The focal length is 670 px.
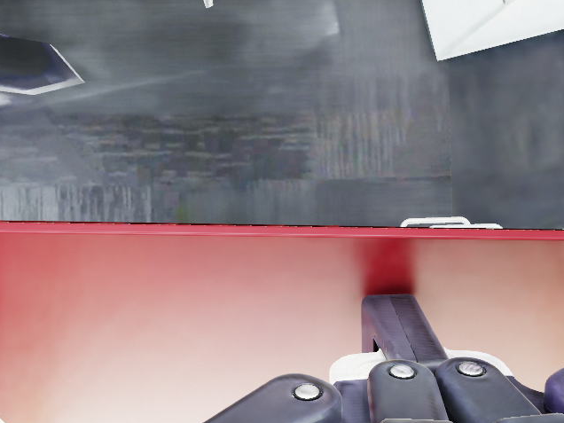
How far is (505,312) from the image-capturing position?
17.5 cm

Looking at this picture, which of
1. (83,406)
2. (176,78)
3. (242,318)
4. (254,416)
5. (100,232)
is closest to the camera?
(254,416)

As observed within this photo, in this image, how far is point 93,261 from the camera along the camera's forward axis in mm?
149

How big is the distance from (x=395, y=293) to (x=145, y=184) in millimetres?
1071

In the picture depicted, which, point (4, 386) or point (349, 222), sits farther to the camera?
point (349, 222)

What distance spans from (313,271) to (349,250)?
1.2 cm

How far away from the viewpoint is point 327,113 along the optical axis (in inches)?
47.66

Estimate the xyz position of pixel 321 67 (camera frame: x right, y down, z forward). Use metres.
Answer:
(0.071, -0.258, 1.209)

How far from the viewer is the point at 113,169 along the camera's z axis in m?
1.20

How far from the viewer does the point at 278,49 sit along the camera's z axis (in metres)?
1.21

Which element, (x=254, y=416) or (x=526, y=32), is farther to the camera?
(x=526, y=32)

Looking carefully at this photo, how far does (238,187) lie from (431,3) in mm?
463

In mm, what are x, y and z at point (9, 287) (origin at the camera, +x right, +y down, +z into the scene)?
(-65, 18, 160)

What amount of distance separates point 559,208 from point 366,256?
3.893 feet

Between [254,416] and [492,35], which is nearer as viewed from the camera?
[254,416]

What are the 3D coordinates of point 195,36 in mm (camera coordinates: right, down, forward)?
(-154, -311, 1199)

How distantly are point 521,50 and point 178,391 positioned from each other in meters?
1.16

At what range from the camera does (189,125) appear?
1.20 meters

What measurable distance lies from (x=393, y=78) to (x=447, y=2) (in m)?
0.17

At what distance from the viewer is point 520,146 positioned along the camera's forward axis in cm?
122.6

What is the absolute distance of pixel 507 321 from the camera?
0.18 metres

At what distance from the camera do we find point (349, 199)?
1.21 metres

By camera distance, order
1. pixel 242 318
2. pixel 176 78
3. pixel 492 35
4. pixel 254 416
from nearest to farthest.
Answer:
pixel 254 416 < pixel 242 318 < pixel 492 35 < pixel 176 78
